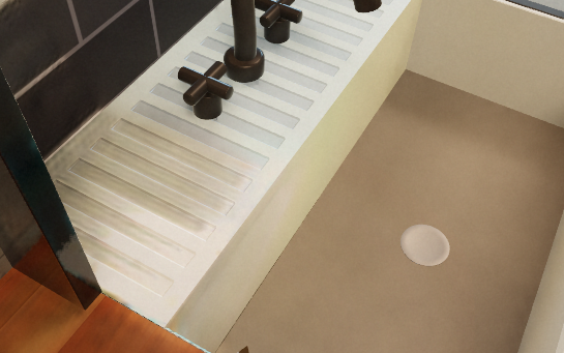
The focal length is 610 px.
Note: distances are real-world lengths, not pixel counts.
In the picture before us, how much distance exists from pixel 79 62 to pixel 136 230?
97mm

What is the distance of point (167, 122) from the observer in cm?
36.1

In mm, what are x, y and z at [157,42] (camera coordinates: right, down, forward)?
(-79, -85, 387)

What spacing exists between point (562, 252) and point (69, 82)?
308 mm

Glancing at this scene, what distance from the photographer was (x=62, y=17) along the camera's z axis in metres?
0.304

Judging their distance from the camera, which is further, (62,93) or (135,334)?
(62,93)

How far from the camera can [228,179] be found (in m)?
0.335

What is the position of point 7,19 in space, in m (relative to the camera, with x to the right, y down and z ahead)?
(-0.124, -0.071, 0.274)

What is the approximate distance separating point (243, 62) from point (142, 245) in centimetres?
13.4

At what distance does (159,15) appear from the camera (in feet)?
1.236

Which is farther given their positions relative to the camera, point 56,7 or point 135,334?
point 56,7

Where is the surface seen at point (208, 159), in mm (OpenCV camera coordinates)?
(-42, -9, 344)

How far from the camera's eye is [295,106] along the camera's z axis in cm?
37.3

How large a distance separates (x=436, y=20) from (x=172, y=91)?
0.234 meters

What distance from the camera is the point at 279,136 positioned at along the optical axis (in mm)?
357

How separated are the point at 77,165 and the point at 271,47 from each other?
15.1cm

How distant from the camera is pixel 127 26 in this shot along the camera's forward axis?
0.353m

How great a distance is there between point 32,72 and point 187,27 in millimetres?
135

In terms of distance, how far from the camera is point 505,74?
48.9cm

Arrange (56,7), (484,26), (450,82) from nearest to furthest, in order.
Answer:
(56,7) < (484,26) < (450,82)

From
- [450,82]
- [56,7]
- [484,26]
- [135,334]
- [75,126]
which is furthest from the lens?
[450,82]

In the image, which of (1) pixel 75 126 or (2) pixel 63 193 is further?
(1) pixel 75 126

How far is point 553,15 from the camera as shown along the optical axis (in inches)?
17.36
